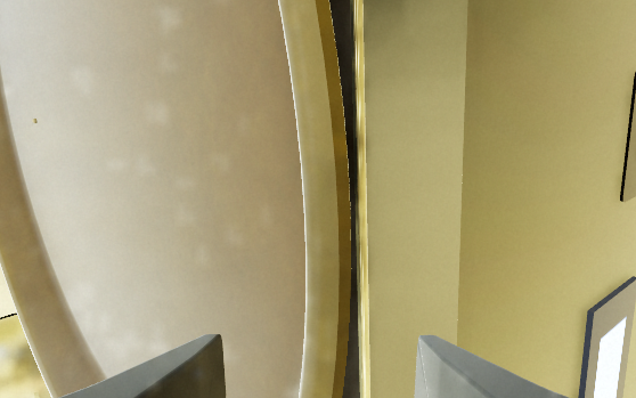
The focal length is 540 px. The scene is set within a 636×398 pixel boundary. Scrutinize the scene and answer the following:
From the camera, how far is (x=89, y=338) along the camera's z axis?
302mm

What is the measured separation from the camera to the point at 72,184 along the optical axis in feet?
0.87

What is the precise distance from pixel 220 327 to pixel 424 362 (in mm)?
106

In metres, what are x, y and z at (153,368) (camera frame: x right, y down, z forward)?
(-0.019, 0.020, 0.063)

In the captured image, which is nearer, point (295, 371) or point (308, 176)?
point (308, 176)

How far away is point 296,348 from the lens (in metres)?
0.14

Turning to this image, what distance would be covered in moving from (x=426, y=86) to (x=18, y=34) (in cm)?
24.2

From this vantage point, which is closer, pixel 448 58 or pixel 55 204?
pixel 448 58

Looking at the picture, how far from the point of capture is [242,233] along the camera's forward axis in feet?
0.50

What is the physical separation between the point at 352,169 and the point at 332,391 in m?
0.05

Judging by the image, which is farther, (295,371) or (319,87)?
(295,371)

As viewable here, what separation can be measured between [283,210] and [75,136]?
0.501 feet

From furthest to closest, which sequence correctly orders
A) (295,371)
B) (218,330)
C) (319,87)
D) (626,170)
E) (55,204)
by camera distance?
(55,204) → (626,170) → (218,330) → (295,371) → (319,87)

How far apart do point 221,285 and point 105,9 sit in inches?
4.15

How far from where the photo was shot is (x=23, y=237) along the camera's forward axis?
34.1 centimetres

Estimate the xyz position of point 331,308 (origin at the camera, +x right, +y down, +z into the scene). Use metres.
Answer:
(0.002, 0.019, 0.092)

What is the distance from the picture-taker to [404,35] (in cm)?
11.9

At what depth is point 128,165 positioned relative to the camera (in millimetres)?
205

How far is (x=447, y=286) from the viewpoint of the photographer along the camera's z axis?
0.15 metres

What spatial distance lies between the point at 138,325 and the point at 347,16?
176 mm

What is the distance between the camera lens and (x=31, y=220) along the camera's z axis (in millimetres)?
342

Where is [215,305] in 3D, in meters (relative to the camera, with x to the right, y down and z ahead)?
(-0.033, 0.034, 0.174)

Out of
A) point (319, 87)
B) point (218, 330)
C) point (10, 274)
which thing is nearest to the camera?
point (319, 87)
